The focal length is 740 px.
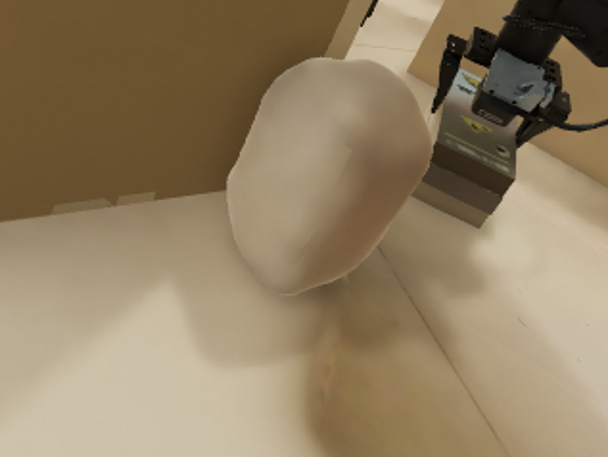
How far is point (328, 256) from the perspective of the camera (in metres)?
0.617

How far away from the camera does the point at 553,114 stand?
2.527ft

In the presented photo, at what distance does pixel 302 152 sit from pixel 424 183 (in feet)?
0.931

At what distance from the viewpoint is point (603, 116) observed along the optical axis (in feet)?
3.068

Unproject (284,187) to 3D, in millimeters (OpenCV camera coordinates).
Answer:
(-14, -34, 579)

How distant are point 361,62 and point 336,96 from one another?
0.204 ft

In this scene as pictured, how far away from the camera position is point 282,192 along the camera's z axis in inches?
22.99

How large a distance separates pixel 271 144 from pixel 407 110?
0.110 metres

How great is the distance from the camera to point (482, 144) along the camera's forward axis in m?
0.801

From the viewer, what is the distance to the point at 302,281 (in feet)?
2.069

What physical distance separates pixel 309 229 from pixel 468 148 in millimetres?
276

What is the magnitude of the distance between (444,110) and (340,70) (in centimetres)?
28.8

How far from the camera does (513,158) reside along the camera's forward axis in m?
0.805

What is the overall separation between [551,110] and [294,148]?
1.120 ft

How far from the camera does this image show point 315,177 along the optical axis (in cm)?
55.8

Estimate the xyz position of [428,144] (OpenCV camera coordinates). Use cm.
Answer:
(9.9, -6.7, 58.0)

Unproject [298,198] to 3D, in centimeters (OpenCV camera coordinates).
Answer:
(-0.4, -2.4, 57.6)

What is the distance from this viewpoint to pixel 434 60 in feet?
3.239
